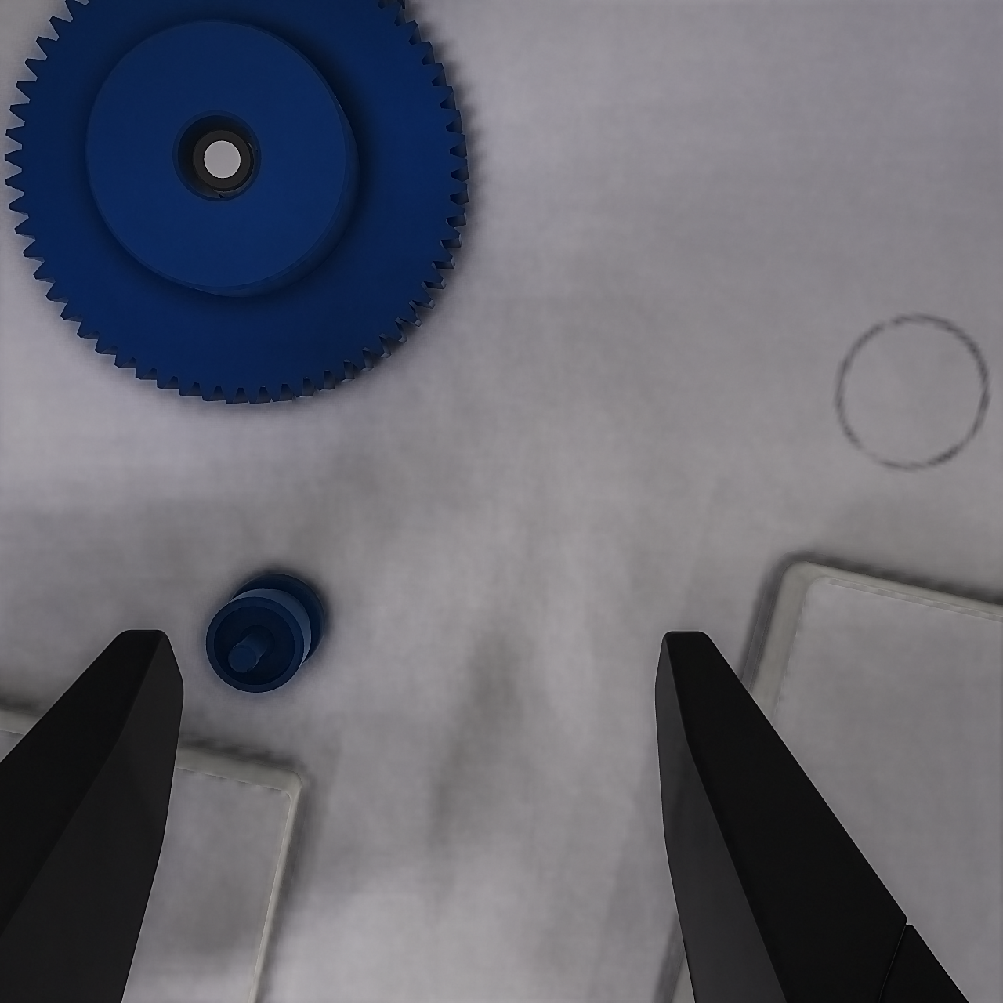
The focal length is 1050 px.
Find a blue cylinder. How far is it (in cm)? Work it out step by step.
Location: (261, 612)
Opposite edges: (221, 678), (309, 586)
Span in the image = √((309 − 221)² + (678 − 586)²) = 127 px
True span ≈ 1.9 cm
Distance from the camera = focal length × true span ÷ span in the image = 1050 × 1.9 ÷ 127 = 15.7 cm
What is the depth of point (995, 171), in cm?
15.2
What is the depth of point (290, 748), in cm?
16.1
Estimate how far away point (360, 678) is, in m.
0.160
